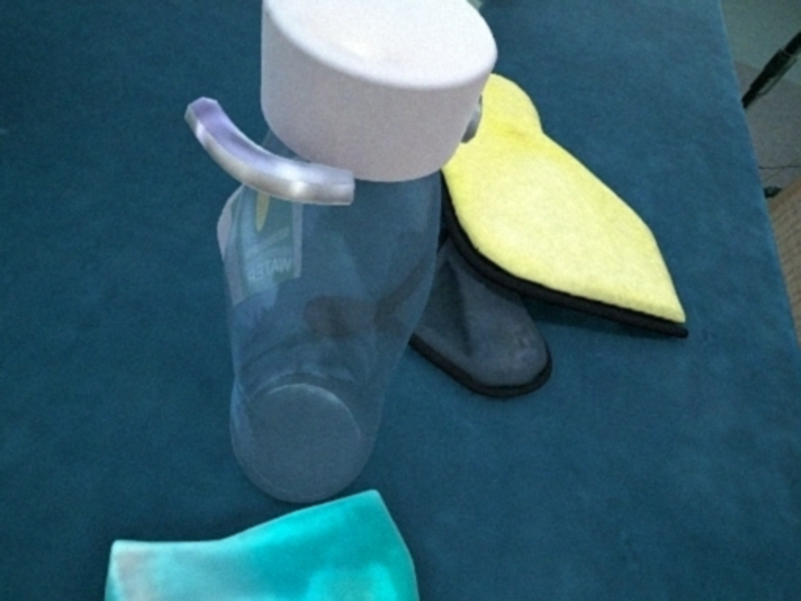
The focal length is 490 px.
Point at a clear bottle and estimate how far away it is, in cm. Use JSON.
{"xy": [357, 273], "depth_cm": 8.4}
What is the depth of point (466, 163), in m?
0.295
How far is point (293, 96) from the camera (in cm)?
6.3
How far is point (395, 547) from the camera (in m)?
0.174
